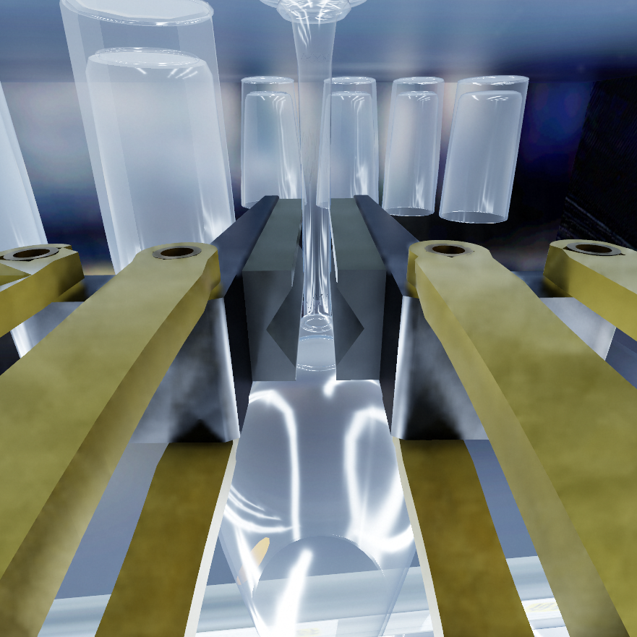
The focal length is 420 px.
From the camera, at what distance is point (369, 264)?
6.6 cm

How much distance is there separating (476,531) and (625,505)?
34 millimetres

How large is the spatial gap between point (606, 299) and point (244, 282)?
0.047 meters

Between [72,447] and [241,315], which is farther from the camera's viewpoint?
[241,315]

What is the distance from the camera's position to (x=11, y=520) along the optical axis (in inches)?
0.67

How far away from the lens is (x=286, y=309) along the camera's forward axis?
0.276 feet

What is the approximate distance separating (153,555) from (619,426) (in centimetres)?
4.5

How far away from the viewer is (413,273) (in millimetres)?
53

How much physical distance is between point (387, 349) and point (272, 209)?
59 mm

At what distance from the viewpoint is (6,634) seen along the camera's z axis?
0.015 metres

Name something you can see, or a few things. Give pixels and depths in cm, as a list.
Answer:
- clear tall glass [139,163]: 17.8 cm

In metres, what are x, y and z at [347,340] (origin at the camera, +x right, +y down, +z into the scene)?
(0.005, 0.004, 0.073)

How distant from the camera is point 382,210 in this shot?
0.103 m

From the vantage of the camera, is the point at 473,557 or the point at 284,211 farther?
the point at 284,211

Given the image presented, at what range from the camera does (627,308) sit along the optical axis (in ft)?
0.133

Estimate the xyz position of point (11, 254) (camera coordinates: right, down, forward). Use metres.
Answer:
(-0.038, -0.008, 0.053)

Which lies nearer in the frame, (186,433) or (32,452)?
(32,452)

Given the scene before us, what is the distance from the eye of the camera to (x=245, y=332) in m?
0.066
